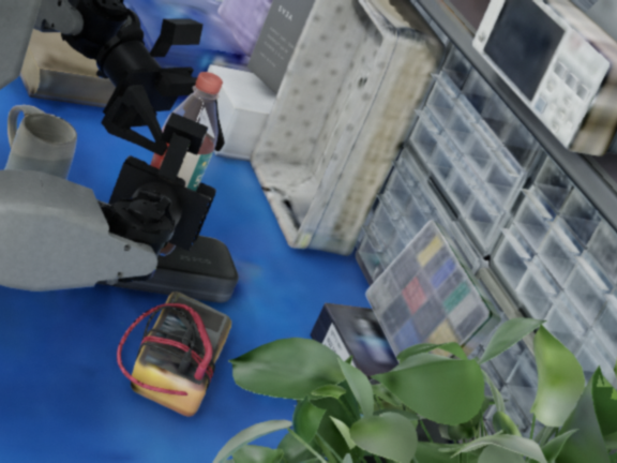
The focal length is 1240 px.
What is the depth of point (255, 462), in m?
1.092
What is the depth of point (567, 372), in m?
1.096
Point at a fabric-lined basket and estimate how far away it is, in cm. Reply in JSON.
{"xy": [329, 98], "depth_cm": 188.5}
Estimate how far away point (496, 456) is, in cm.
102.1
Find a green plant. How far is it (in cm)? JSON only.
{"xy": [441, 393], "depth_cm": 111.2}
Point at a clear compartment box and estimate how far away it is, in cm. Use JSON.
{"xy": [424, 308], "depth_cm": 148.9}
